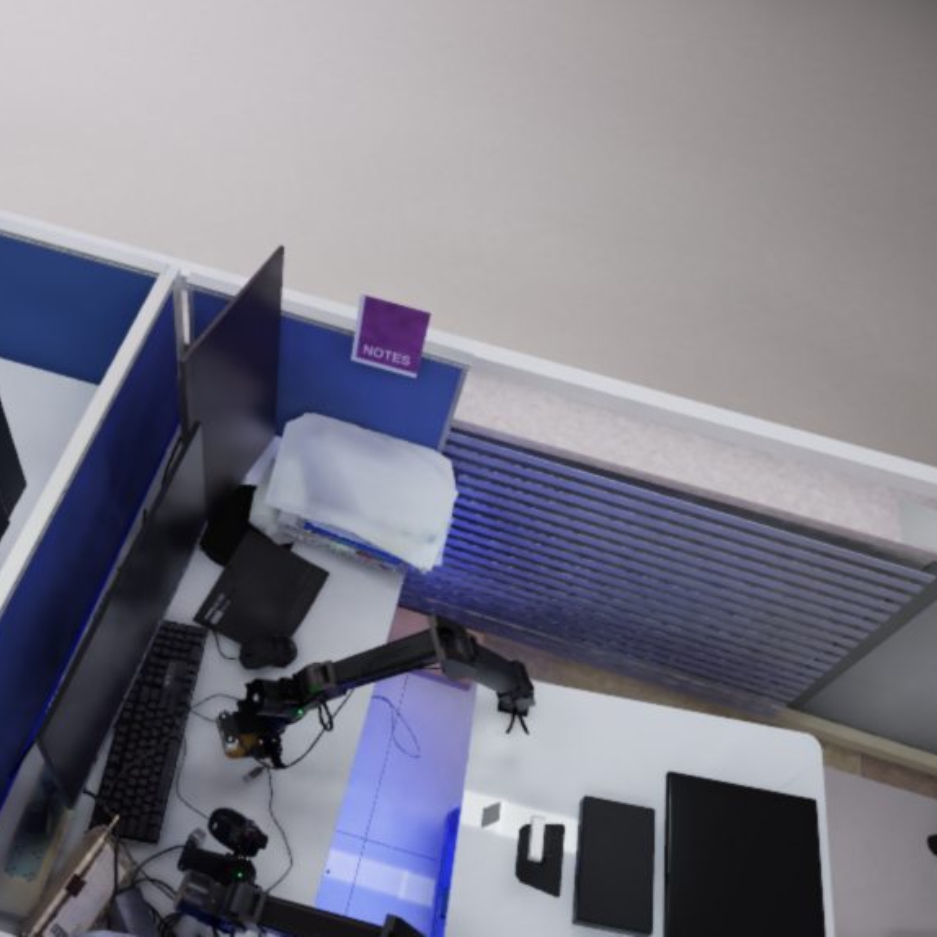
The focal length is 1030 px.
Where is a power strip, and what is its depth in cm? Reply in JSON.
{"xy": [25, 864], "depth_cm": 183.1}
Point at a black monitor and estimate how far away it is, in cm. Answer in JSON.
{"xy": [244, 353], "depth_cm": 197.4}
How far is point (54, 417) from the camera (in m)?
2.394
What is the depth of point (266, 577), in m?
2.226
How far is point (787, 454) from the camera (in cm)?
231.3
